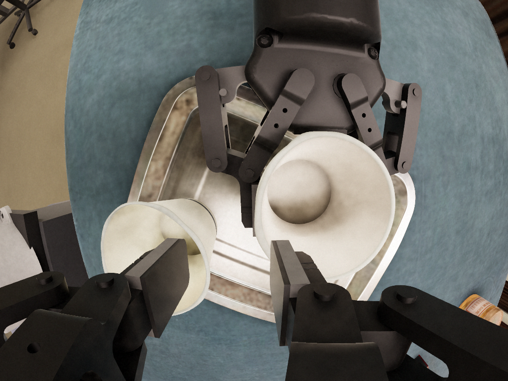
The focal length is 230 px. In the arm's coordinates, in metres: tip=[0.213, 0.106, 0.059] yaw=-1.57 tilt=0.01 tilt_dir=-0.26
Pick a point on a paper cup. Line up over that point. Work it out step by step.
Paper cup: pixel (300, 206)
Where the gripper would land: (241, 209)
Offset right in the image ≈ 0.050 m
Offset up in the image ≈ 0.006 m
Image right, in the arm's axes = (cos(yaw), sin(yaw)) = (cos(-1.57), sin(-1.57)) = (0.001, -1.000)
Image up, in the arm's axes = (-sin(yaw), cos(yaw)) = (1.000, 0.001)
Move = offset right · image right + offset up · image up = 0.050 · (0.001, -1.000) + 0.006 · (1.000, 0.001) = (0.006, -0.050) m
Target = tip + move = (0.213, 0.106) + (0.006, -0.050) = (0.219, 0.056) m
Length of the move = √(0.006² + (-0.050)²) = 0.050 m
Lined up before moving (within 0.02 m)? 0.050 ≥ 0.02, so no
